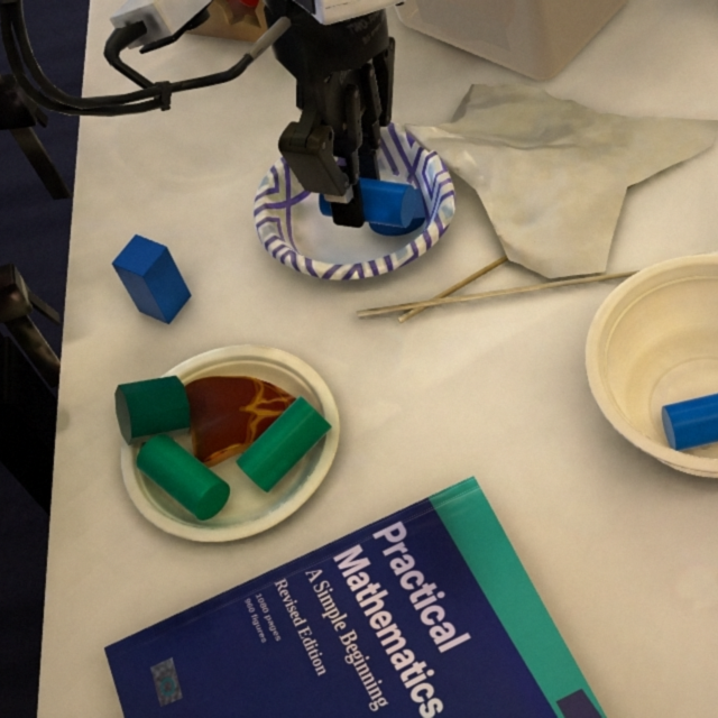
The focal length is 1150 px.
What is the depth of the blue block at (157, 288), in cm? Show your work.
Actual size ≈ 6.6 cm
Endpoints: (130, 240), (174, 317)
Size in pixels = √((174 − 130)² + (317 − 240)²) = 89 px
Depth = focal length × actual size ÷ size in pixels = 1150 × 6.6 ÷ 89 = 85.3 cm
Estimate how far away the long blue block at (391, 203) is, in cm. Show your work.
Actual size ≈ 3.8 cm
Endpoints: (362, 199), (415, 207)
Size in pixels = √((415 − 362)² + (207 − 199)²) = 54 px
Depth = focal length × actual size ÷ size in pixels = 1150 × 3.8 ÷ 54 = 80.9 cm
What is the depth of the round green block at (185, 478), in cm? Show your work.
Actual size ≈ 6.6 cm
Endpoints: (144, 444), (221, 508)
Size in pixels = √((221 − 144)² + (508 − 444)²) = 100 px
Depth = focal length × actual size ÷ size in pixels = 1150 × 6.6 ÷ 100 = 75.9 cm
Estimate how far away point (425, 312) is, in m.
0.813
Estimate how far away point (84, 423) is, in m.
0.807
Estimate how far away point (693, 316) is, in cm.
74.7
